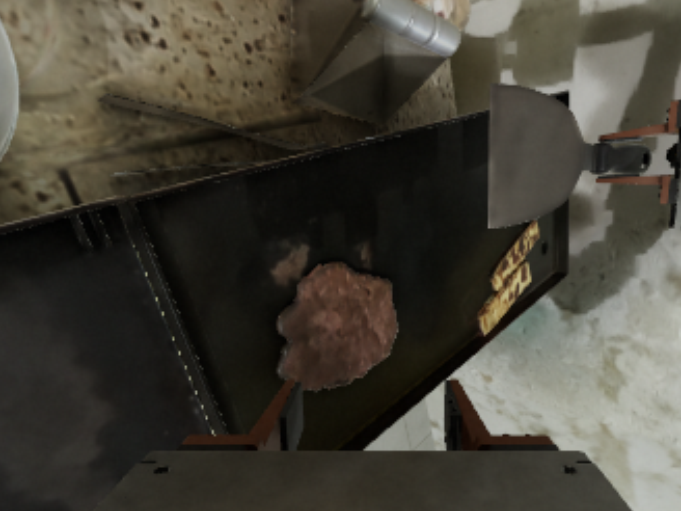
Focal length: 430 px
**Could you estimate how far the black handled metal spatula at (x=534, y=133) is from the fingertips of the gripper?**
11 inches

**From the wrist camera, does the meat patty at (x=324, y=316) show up left or right of the gripper?**
left

**Compute the depth of the metal burger press at (x=385, y=34) in camera coordinates.**
19 inches

**Measure how far the metal burger press at (x=385, y=34) sits above or below the gripper's centerline in the wrist view.**
11 inches up

